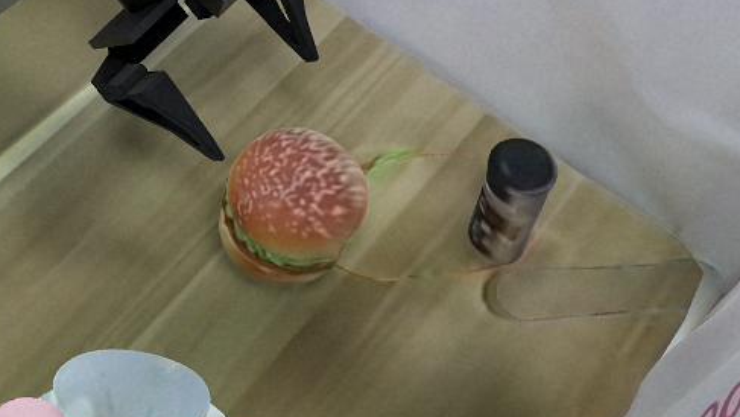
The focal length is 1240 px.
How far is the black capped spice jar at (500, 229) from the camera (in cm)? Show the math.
True span ≈ 4.2 cm
Opposite edges: (471, 219), (528, 240)
Apparent span = √((528 − 471)² + (240 − 219)²) = 61 px
Distance = focal length × true span ÷ apparent span = 1240 × 4.2 ÷ 61 = 85.4 cm
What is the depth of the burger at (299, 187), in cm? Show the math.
True span ≈ 10.9 cm
Opposite edges: (255, 278), (326, 135)
Apparent span = √((326 − 255)² + (278 − 135)²) = 160 px
Distance = focal length × true span ÷ apparent span = 1240 × 10.9 ÷ 160 = 84.5 cm
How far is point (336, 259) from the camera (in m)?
0.865
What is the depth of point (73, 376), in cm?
60.4
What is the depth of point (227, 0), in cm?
65.4
